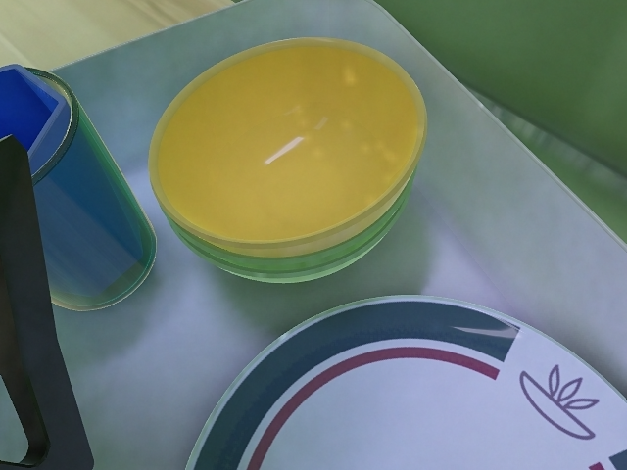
Q1. Judging from the image, how far is the yellow bowl near column 234, row 136 from the point at column 257, row 357? Tell me briefly.
A1. Around 11.3 cm, point to point.

Q2. What's nearer the camera in this picture, the yellow bowl near column 234, row 136 or the point at column 386, row 414? Tell me briefly.
A2. The point at column 386, row 414 is closest.

Q3. 39 cm: is the point at column 325, row 118 farther than that from the camera? Write 1 for yes and 0 for no.
A3. 0

Q4. From the camera's point of view, is the point at column 257, row 357 or the point at column 227, row 103 farther away? Tell me briefly.
A4. The point at column 227, row 103 sits farther back.

